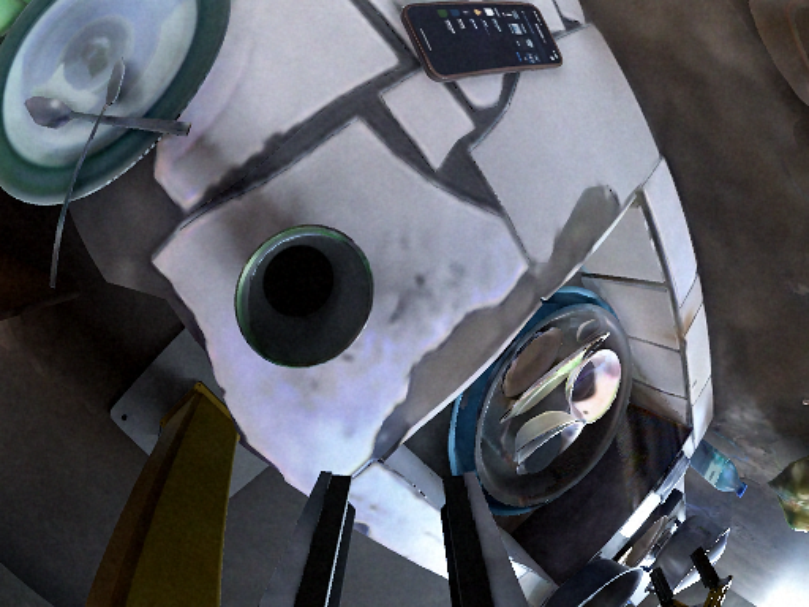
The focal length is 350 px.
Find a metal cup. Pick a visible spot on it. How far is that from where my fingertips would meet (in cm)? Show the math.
Where the fingertips would meet: pixel (397, 496), depth ≈ 12.0 cm
Metal cup: pixel (312, 313), depth ≈ 24.7 cm
Forward = object depth - fingertip depth = 24.7 - 12.0 = 12.7 cm
Right of the fingertips ≈ -6.4 cm
Down from the fingertips ≈ -6.6 cm
Distance = sqrt(forward^2 + right^2 + down^2) = sqrt(12.7^2 + (-6.4)^2 + (-6.6)^2) = 15.7 cm
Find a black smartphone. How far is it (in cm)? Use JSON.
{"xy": [443, 46], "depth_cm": 24.6}
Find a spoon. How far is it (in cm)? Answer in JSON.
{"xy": [112, 95], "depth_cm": 16.4}
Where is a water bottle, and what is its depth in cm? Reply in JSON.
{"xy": [700, 460], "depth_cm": 59.4}
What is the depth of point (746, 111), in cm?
22.5
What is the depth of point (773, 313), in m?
0.34
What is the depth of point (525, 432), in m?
0.55
